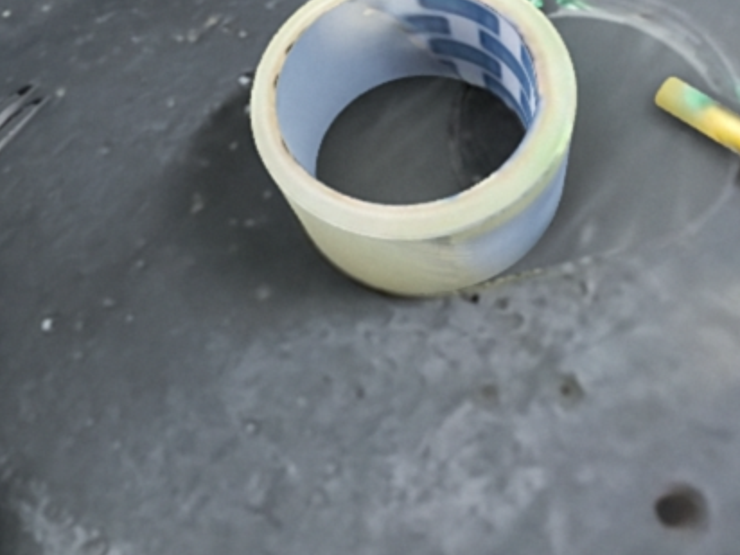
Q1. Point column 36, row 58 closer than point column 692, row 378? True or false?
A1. false

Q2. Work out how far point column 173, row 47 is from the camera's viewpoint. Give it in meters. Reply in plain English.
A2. Point column 173, row 47 lies at roughly 0.315 m from the camera.

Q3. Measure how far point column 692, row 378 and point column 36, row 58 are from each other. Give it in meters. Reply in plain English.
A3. Point column 692, row 378 and point column 36, row 58 sit about 0.283 m from each other.

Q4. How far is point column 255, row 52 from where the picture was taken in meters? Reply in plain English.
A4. Looking through the camera, point column 255, row 52 is about 0.308 m away.

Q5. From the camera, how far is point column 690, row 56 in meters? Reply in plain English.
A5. Point column 690, row 56 appears at a camera distance of 0.280 m.

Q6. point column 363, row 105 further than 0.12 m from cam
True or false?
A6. true

